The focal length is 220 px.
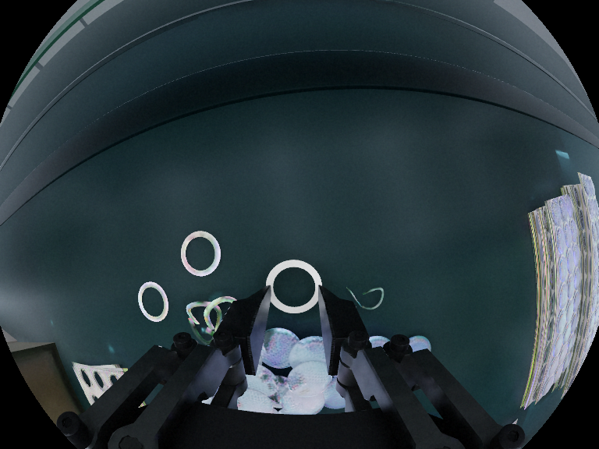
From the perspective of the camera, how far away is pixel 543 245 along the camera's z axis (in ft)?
0.437

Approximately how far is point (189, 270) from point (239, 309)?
84 mm

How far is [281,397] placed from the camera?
0.405ft

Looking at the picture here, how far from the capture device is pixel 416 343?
0.426 feet

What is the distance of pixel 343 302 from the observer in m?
0.090

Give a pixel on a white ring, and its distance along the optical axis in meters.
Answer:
(288, 309), 0.124 meters

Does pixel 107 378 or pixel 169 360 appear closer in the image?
pixel 169 360

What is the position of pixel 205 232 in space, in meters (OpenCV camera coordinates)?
(-0.069, 0.006, 0.149)

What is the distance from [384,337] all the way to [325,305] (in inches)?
3.22

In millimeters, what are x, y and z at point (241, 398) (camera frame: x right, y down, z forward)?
(-41, 124, 116)

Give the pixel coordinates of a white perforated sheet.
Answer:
(106, 376)

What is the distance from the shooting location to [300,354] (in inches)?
4.99

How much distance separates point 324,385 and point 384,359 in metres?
0.111

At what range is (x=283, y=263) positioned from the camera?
12.5 cm

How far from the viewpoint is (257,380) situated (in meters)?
0.121

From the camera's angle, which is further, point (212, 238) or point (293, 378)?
point (212, 238)

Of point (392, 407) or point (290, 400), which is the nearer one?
point (392, 407)

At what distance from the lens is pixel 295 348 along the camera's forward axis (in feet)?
0.420

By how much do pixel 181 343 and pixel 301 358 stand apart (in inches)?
3.89
